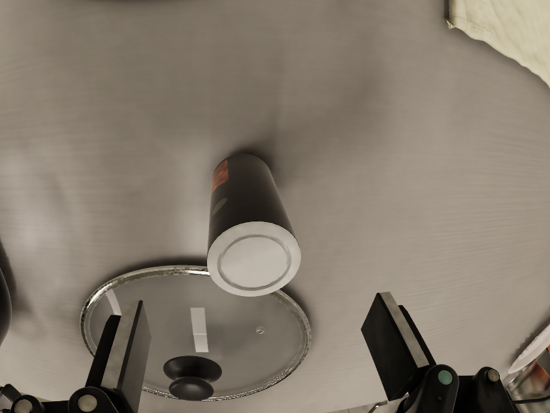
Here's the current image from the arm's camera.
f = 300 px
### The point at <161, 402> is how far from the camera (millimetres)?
353 millimetres

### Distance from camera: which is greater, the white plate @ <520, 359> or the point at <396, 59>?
The white plate @ <520, 359>

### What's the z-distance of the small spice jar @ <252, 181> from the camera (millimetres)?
155 millimetres

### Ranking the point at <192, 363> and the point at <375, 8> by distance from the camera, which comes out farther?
The point at <192, 363>

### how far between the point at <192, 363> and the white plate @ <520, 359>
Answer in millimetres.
892 millimetres

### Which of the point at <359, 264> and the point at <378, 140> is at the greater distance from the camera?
The point at <359, 264>

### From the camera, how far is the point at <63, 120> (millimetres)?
161 millimetres

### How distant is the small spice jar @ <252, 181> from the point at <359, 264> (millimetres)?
154 millimetres

